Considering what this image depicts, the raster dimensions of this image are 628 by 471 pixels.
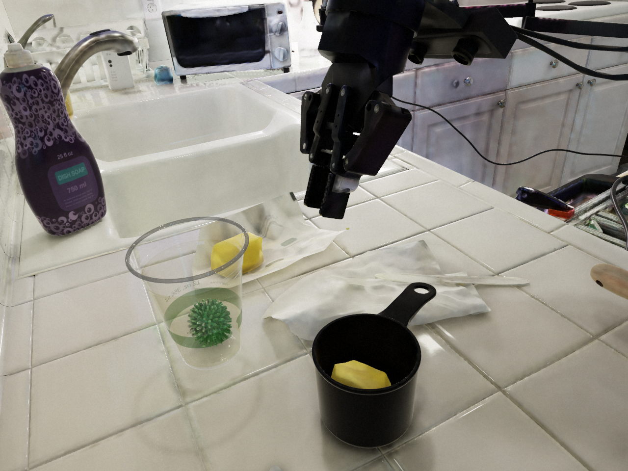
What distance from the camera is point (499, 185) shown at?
212.9cm

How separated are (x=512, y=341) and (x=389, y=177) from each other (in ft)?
1.212

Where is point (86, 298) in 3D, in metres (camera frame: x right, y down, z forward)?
(-0.244, 0.068, 0.498)

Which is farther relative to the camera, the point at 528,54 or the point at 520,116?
the point at 520,116

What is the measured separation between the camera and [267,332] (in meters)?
0.434

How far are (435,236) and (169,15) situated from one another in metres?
1.174

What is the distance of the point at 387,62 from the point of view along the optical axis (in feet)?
1.142

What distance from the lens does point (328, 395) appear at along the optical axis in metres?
0.311

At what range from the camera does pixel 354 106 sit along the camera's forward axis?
0.363 meters

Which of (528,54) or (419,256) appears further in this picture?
(528,54)

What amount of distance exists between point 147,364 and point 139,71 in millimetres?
1378

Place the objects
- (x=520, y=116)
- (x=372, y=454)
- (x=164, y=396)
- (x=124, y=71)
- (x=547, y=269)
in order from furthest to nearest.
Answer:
(x=520, y=116)
(x=124, y=71)
(x=547, y=269)
(x=164, y=396)
(x=372, y=454)

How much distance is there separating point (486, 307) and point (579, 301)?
94 millimetres

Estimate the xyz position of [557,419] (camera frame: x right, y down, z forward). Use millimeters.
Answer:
(176, 133, 336)

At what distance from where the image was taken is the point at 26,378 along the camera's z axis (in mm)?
404

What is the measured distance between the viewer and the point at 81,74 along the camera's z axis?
5.077 ft

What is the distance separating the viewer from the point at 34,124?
21.83 inches
